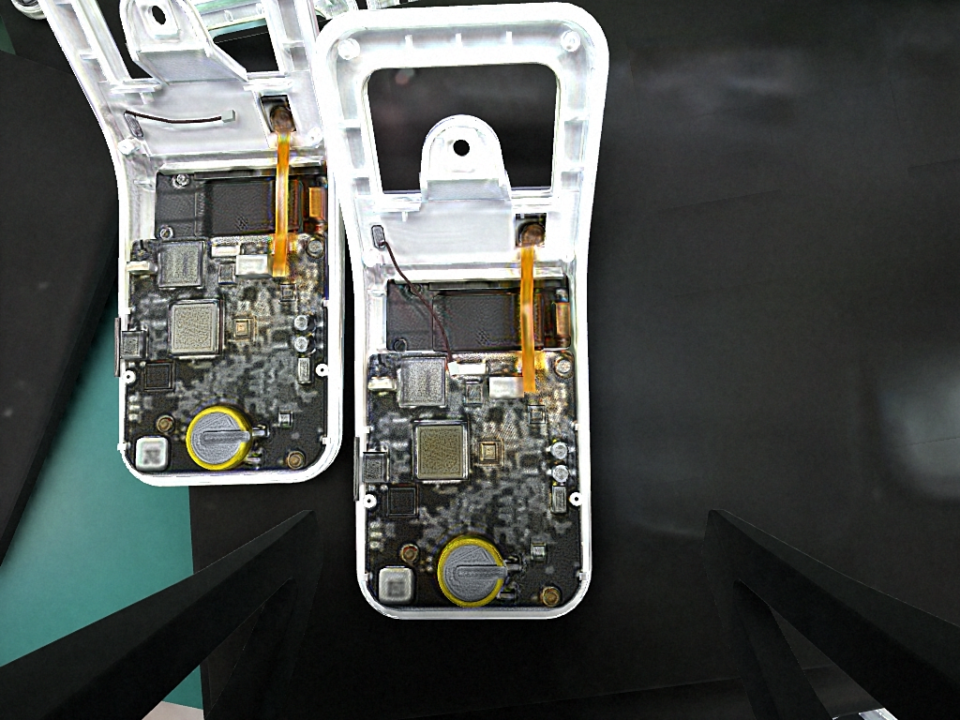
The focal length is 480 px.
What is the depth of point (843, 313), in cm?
16.6
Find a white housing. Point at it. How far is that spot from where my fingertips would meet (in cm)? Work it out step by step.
Where the fingertips would meet: pixel (508, 530), depth ≈ 11.3 cm
White housing: pixel (444, 333), depth ≈ 15.4 cm
Forward = object depth − fingertip depth = 15.4 − 11.3 = 4.1 cm
Right of the fingertips ≈ -1.8 cm
Down from the fingertips ≈ -4.8 cm
Total distance = √(forward² + right² + down²) = √(4.1² + (-1.8)² + (-4.8)²) = 6.6 cm
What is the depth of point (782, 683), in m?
0.086
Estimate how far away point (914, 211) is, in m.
0.168
